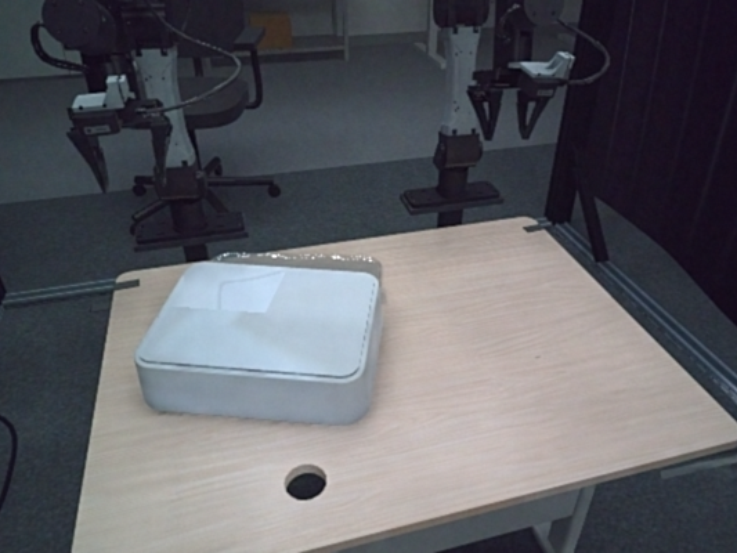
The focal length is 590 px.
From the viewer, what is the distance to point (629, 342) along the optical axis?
0.879 m

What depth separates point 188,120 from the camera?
6.827ft

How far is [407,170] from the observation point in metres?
2.813

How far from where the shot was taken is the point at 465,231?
1.154 meters

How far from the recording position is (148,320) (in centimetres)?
93.7

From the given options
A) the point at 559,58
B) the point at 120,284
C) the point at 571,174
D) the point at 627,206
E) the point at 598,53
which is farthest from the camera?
the point at 627,206

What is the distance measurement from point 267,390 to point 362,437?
133 millimetres

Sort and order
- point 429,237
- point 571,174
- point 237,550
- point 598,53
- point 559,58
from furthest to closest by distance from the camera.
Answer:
point 571,174, point 598,53, point 429,237, point 559,58, point 237,550

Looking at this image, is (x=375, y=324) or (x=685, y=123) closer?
(x=375, y=324)

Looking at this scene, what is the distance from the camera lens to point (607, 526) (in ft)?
4.203

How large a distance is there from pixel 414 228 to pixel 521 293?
4.575 feet

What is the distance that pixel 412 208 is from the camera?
1.220 m

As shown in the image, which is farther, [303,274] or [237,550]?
[303,274]

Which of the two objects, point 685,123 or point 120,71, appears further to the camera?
point 685,123

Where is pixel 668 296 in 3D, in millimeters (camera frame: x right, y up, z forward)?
(1017, -68, 1967)

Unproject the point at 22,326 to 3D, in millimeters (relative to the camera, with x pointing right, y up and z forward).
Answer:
(-1083, -159, 1877)

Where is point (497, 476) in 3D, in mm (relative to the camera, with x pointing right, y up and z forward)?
(151, -235, 688)

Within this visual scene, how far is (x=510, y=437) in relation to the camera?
0.734m

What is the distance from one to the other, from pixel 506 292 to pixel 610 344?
0.617 ft

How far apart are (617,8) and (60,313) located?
7.372ft

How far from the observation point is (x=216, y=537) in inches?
24.87

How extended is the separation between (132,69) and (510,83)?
0.517 metres

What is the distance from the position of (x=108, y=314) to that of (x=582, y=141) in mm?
1762
